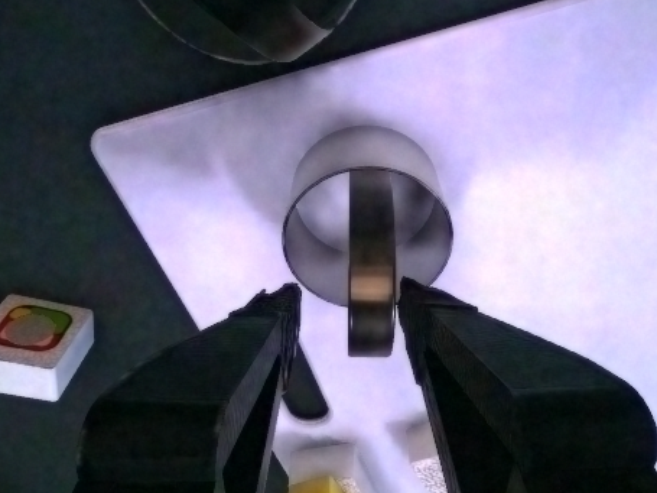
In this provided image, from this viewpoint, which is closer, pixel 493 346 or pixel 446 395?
pixel 493 346

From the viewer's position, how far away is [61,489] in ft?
1.060

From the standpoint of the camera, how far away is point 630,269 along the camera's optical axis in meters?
0.198

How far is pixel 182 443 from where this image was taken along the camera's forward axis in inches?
2.69

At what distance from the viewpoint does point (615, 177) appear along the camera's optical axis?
0.176m

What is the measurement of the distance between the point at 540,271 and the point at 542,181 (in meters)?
0.042

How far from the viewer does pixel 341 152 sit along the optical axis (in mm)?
152

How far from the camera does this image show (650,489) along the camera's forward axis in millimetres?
65

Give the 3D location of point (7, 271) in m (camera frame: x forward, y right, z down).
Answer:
(0.221, -0.141, 0.011)

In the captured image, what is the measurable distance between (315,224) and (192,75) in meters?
0.068

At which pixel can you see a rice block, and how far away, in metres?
(341, 467), 0.259 metres

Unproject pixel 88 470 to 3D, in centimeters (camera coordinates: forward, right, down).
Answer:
(6.8, -3.3, 3.1)

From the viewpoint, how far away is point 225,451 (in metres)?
0.073

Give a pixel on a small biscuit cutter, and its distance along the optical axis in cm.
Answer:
[376, 258], 12.0 cm

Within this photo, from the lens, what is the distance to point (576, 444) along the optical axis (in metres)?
0.066

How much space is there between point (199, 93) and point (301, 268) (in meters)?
0.070
